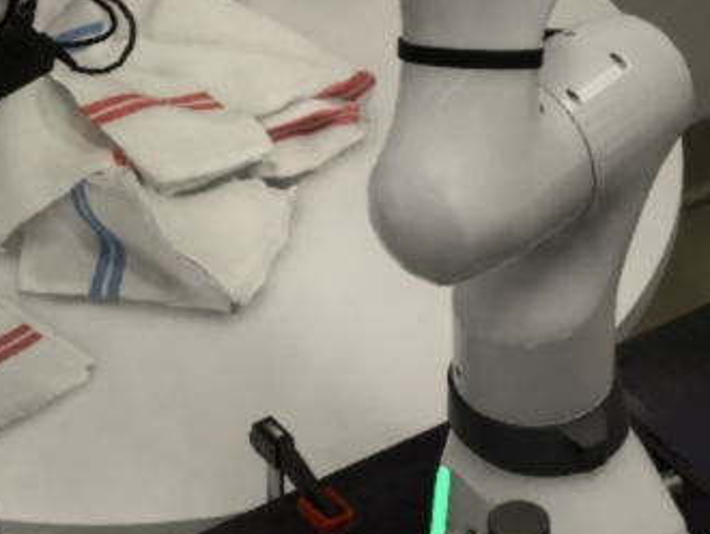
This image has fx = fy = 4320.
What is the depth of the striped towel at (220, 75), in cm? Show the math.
Physical span ~ 19.5 cm
Opposite edges: (146, 35), (350, 145)
Apparent span = sqrt((350 - 146)**2 + (145 - 35)**2) = 232 px
Distance = focal length * physical span / apparent span = 4320 * 19.5 / 232 = 363.1 cm
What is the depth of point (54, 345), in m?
3.425
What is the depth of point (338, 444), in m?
3.324
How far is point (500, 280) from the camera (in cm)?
288.7
